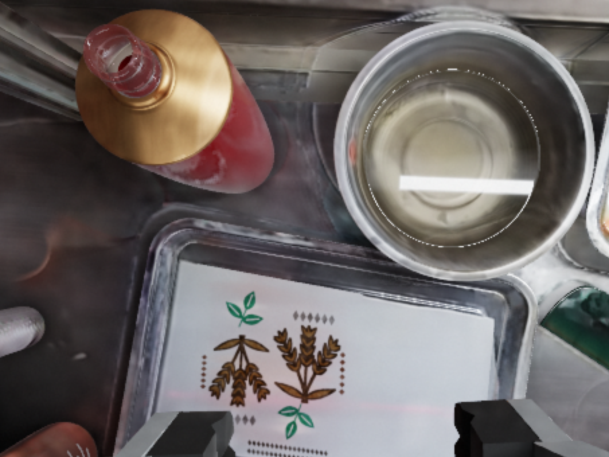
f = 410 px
When the red bottle at (139, 98) and the surface at (62, 46) are compared by distance to the camera, the closer is the red bottle at (139, 98).
Between the surface at (562, 156) and the surface at (280, 125), the one that lies farther from the camera is the surface at (280, 125).
By my estimate, the surface at (338, 69) is 16 inches from the camera.
Of the surface at (77, 370) and the surface at (200, 163), the one with the larger depth is the surface at (77, 370).
The photo places the surface at (360, 299) at a depth of 14 inches.
Measured point to point, the surface at (280, 125) and the red bottle at (139, 98) are 8 inches apart.
